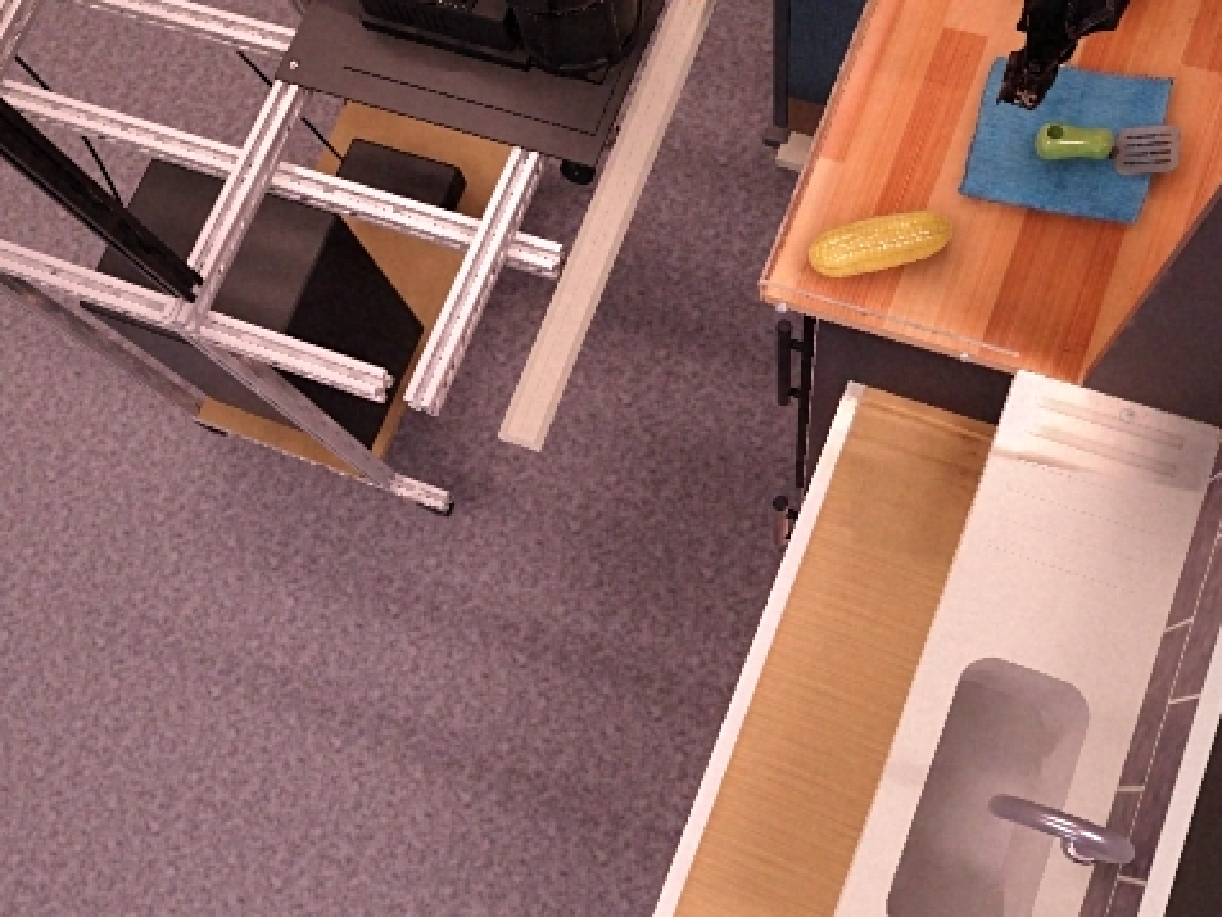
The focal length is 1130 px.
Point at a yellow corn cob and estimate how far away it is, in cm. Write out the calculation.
Position in the image: (874, 247)
Edges: (811, 259), (951, 224)
Size in the image = sqrt((951 - 811)^2 + (259 - 224)^2) = 144 px
Real size ≈ 8.9 cm
Depth = focal length * real size / size in the image = 1130 * 8.9 / 144 = 69.8 cm
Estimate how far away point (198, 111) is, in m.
1.492
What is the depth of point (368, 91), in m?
0.815
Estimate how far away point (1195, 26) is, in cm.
74.1
